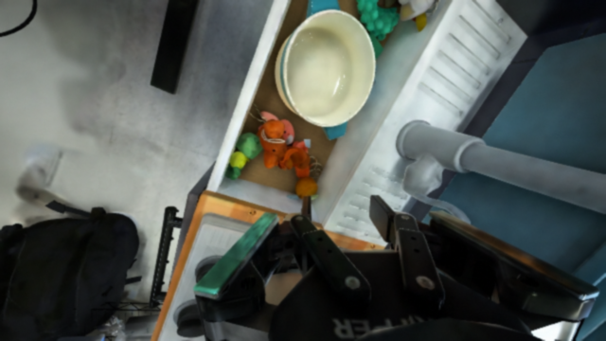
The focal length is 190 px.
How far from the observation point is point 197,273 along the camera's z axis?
0.227 metres

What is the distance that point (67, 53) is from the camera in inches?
22.45

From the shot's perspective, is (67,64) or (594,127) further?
(67,64)

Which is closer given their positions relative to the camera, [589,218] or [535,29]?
[589,218]

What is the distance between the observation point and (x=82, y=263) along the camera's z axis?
68.6 centimetres

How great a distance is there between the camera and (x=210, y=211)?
22.5cm

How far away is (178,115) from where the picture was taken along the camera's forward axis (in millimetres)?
684

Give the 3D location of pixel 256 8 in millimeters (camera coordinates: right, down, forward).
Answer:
(-153, -531, 622)

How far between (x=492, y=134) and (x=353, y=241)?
0.677 feet

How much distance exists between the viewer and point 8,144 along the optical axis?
61.7 centimetres

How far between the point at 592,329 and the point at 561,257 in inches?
3.97

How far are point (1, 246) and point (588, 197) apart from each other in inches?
51.13

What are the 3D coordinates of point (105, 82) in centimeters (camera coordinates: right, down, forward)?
(-63.6, -28.2, 61.2)

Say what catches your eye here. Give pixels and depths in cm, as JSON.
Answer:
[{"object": "tap spout", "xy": [519, 174], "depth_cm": 13.4}, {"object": "tap lever", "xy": [458, 215], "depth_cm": 16.2}, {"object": "orange plush toy", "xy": [290, 156], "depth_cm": 24.8}, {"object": "green toy grapes", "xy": [378, 25], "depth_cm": 24.9}]

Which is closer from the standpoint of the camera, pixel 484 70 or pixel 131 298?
pixel 484 70

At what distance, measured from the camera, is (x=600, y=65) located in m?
0.142

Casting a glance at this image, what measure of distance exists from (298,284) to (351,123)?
0.884 feet

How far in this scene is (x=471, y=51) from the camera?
0.219m
